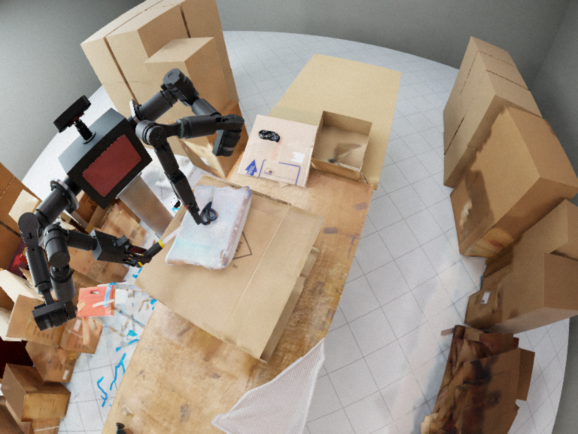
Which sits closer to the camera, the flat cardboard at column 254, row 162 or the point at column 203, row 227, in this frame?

The point at column 203, row 227

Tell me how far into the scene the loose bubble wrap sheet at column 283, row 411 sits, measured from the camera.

Roughly 94.2 cm

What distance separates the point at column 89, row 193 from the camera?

Roughly 87.4 cm

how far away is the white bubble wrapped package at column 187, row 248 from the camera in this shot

Roughly 95.0 cm

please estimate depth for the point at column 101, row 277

Roughly 189.5 cm

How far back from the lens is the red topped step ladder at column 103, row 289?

Roughly 153.6 cm

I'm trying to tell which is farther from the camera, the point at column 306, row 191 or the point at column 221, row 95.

The point at column 221, row 95

